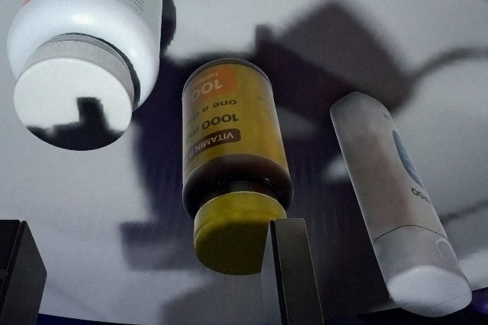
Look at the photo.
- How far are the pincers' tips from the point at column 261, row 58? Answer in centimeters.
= 17.8
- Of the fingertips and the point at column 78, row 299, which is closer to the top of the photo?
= The fingertips.
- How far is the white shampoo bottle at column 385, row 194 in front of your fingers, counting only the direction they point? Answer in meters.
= 0.084
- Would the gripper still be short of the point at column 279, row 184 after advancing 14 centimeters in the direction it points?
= Nope.
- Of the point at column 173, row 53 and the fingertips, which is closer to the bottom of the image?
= The fingertips.
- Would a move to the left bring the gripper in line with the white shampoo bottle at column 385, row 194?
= Nope.
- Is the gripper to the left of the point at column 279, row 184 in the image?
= Yep.
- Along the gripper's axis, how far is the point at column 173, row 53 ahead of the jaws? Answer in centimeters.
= 16.0
